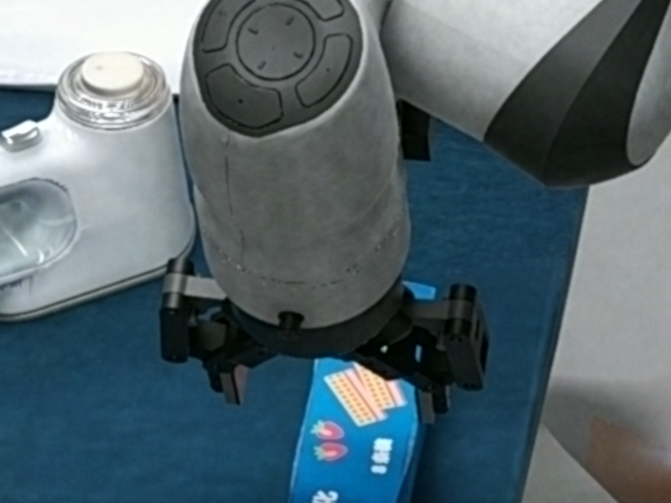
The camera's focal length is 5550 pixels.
Okay, how far behind pixel [581, 76] does the white handheld steamer at [22, 239] sit (metres)?
=> 0.49
Report the depth value at pixel [46, 100]. I need it in metres.
=> 2.86
The blue box at [332, 469] farther than pixel [299, 81] by (metres)?
=> 0.37
How far is pixel [478, 210] from me, looking through this camera (metres)?
=> 2.79
